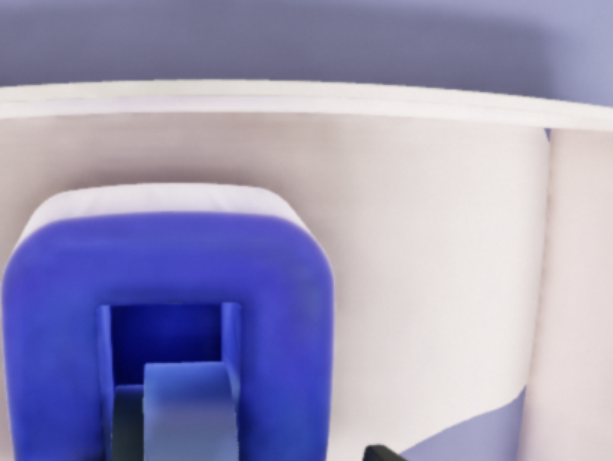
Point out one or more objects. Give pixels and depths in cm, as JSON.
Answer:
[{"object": "tape roll", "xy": [164, 451], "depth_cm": 8.8}]

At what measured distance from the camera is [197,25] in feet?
0.47

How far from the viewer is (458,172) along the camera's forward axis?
15.8 centimetres

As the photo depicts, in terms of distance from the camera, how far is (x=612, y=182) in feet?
0.45

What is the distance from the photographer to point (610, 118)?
91 millimetres

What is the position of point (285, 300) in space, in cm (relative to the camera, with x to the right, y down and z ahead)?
(-0.3, 1.0, 10.0)

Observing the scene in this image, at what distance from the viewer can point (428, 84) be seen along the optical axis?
155mm

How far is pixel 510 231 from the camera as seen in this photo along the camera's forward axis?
0.535 feet

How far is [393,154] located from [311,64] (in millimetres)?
27

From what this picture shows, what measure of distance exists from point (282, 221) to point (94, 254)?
0.092 ft

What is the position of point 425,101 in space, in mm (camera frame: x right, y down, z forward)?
(15, -16, 85)

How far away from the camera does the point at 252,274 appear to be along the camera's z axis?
99 mm

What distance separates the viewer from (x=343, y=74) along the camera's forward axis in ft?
0.50
